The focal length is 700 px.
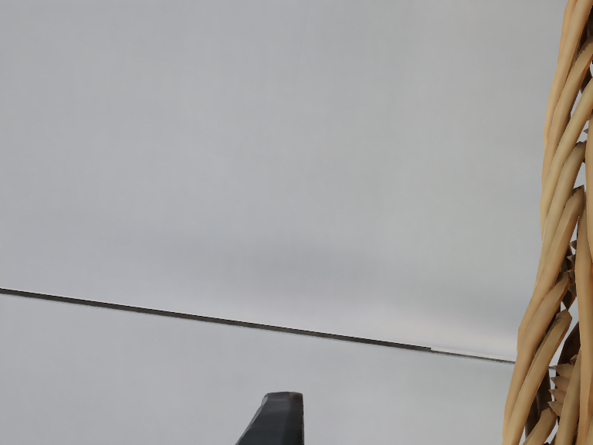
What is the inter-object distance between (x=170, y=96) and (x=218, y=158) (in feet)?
0.104

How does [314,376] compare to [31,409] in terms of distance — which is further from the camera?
[314,376]

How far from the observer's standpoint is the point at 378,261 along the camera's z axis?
1.004ft

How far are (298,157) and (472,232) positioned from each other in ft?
0.281

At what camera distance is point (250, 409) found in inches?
11.79

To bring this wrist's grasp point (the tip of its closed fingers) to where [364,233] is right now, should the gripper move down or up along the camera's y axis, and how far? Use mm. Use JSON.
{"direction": "up", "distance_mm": 29}

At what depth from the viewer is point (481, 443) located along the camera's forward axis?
0.320m

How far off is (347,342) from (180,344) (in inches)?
2.82

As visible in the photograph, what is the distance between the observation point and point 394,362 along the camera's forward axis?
311 mm

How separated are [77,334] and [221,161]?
0.091m

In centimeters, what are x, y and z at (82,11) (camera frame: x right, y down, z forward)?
(-8.4, -8.3, 27.7)

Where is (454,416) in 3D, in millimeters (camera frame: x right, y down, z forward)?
(71, 87, 317)

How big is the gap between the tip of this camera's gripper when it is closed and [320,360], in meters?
0.194

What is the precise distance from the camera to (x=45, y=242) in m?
0.280

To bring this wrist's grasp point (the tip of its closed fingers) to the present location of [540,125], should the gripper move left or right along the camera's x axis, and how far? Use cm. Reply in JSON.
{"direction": "right", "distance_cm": 5.9}

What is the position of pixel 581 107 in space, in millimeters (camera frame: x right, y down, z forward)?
(53, -21, 130)

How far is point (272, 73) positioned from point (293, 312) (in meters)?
0.101

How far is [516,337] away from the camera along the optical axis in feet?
1.051

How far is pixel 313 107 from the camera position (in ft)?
0.973

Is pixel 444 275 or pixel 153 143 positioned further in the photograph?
pixel 444 275

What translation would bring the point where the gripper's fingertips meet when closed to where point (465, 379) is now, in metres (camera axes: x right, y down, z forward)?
(0.025, 0.037, 0.201)

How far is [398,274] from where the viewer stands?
30.8 centimetres

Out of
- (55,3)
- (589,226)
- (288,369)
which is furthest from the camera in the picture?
(288,369)

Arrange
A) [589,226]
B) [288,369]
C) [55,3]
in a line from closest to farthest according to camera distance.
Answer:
1. [589,226]
2. [55,3]
3. [288,369]

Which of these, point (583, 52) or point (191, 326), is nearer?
point (583, 52)

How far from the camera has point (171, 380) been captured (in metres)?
0.293

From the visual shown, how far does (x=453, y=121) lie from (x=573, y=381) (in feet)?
0.642
